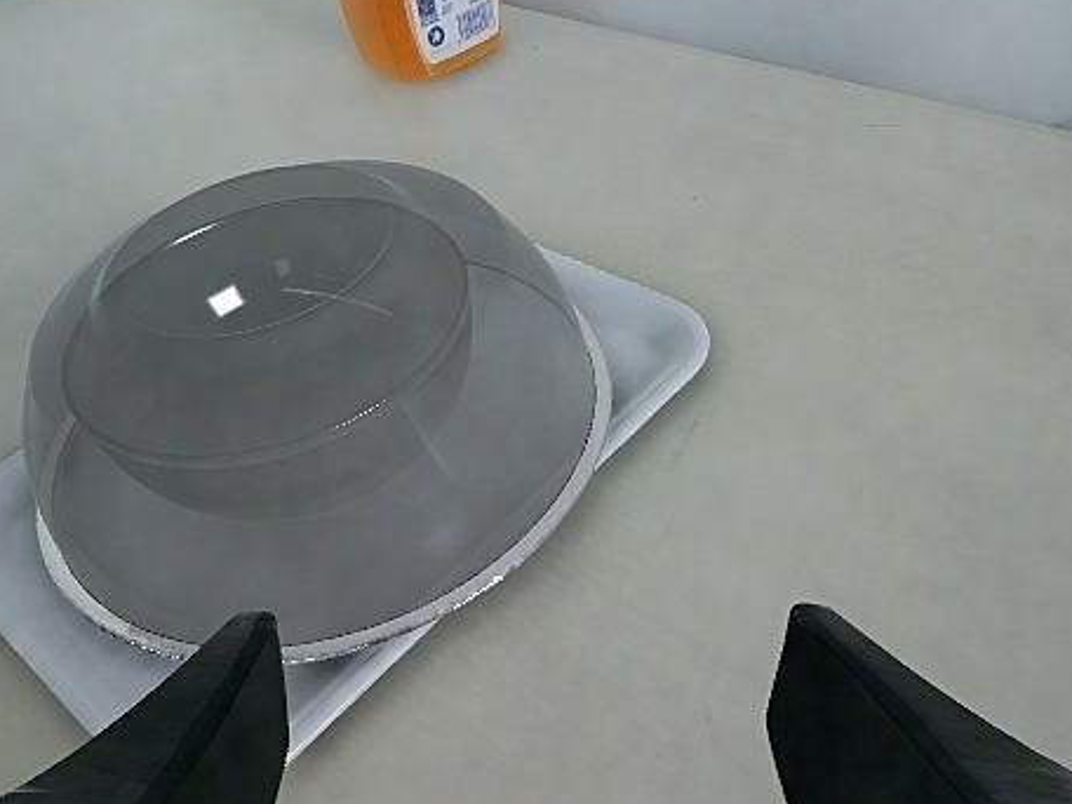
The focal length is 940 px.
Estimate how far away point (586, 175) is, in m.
0.480
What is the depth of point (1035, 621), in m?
0.278
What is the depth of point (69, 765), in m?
0.087
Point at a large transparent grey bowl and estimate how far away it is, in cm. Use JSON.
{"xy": [339, 473], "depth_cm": 26.4}
